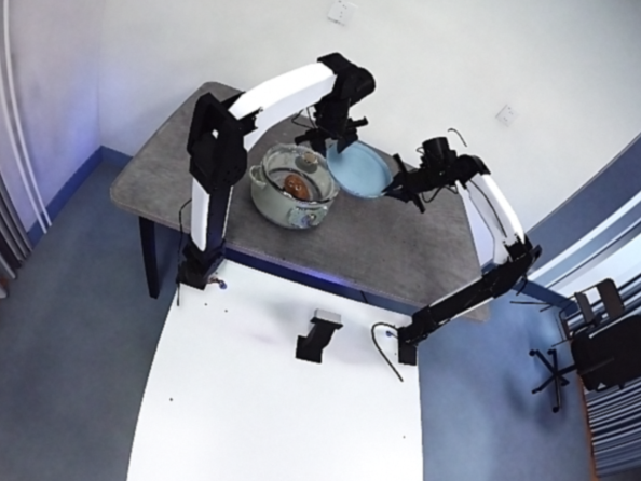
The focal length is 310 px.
The spot at (x=363, y=159) is at a depth of 34.3 inches.
Relative to the camera, the grey green cooking pot at (x=262, y=198) sits at a depth of 33.8 inches.
The camera is separated from the spot at (x=26, y=346) by 36.3 inches.
Relative to the camera, the spot at (x=97, y=36) sits at a depth of 39.2 inches.
The estimated distance from the grey green cooking pot at (x=262, y=198) to the spot at (x=97, y=36) is 48.8 inches.
From where the picture was taken, the spot at (x=420, y=223) is about 48.0 inches away.
In the real scene, the spot at (x=330, y=257) and the spot at (x=597, y=30) are separated by 57.1 inches, point to point.
The 3D distance between the spot at (x=420, y=223) and the spot at (x=363, y=159) comes to 18.8 inches.
